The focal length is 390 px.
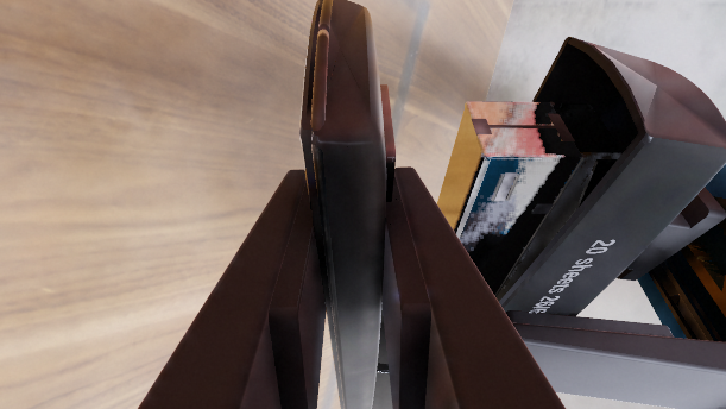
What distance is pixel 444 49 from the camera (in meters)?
0.426

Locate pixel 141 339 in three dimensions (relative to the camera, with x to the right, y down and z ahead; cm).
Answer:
(-13.1, 8.0, 23.3)

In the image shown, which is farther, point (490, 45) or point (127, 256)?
point (490, 45)

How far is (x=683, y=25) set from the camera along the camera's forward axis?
1.460 feet

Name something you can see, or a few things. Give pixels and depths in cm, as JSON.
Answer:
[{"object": "black stapler", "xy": [548, 187], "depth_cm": 6.3}]

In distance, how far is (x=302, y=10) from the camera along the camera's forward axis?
0.258 m

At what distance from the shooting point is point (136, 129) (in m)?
0.196

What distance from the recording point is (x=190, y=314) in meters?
0.256

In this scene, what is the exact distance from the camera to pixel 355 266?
6.1cm

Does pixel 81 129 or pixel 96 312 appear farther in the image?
pixel 96 312

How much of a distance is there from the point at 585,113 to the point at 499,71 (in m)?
0.539

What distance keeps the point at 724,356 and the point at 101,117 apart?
23.5 cm

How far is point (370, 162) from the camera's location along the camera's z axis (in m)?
0.046

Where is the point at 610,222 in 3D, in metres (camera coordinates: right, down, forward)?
(0.039, 0.003, 0.063)

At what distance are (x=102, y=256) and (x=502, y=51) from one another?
53.9 centimetres

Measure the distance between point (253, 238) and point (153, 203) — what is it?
191 millimetres

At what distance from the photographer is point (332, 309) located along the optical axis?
0.071m

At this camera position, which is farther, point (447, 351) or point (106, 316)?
point (106, 316)
